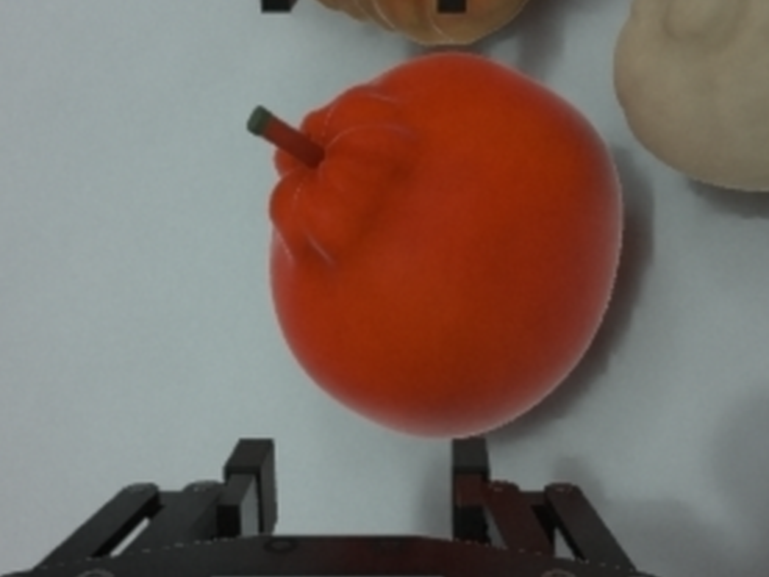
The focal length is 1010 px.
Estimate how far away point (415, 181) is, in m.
0.20
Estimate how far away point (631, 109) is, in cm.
20.3
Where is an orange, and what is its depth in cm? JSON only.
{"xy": [462, 184], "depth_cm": 19.5}
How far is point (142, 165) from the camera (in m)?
0.38
